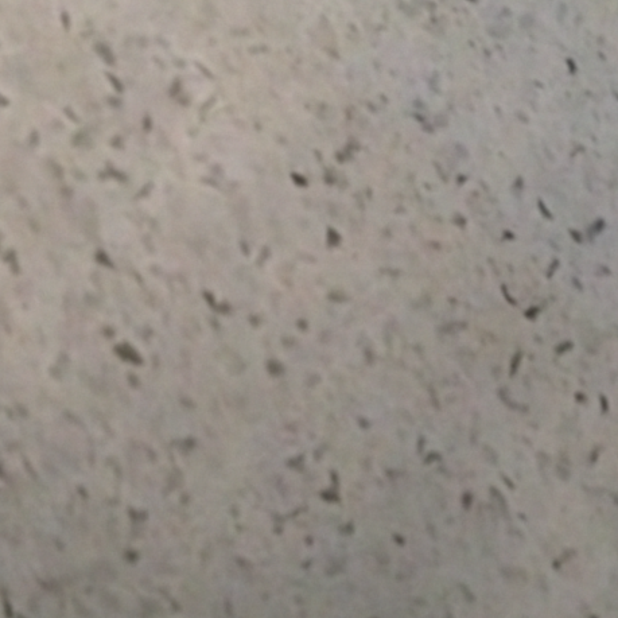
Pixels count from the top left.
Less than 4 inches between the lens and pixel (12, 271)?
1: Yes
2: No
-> 2
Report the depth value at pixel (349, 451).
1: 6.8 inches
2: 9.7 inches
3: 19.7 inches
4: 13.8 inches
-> 1
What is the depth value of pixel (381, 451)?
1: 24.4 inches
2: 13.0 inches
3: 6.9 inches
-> 3
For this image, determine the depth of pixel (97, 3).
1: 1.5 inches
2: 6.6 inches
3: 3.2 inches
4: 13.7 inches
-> 2
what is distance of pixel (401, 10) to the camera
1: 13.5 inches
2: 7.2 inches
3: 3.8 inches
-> 2
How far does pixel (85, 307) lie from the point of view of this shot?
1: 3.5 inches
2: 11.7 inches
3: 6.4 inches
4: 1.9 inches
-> 3
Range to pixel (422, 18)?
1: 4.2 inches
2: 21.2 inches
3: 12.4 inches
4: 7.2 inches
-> 4
